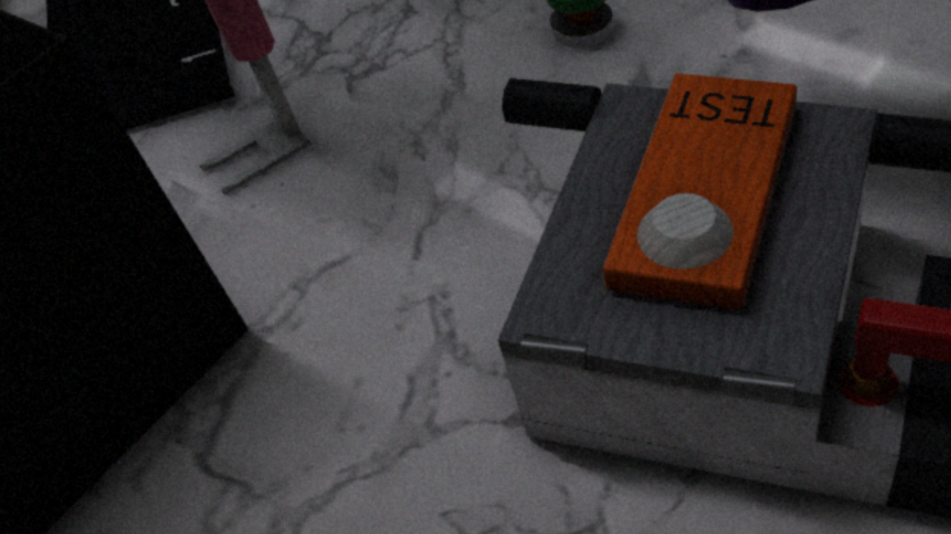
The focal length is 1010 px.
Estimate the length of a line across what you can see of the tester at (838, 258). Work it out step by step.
Real span ≈ 14.1 cm
Endpoints: (794, 488), (868, 108)
Apparent span = √((868 - 794)² + (488 - 108)²) = 387 px
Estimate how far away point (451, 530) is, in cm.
35.9
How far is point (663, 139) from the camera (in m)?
0.36
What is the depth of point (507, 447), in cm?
37.6
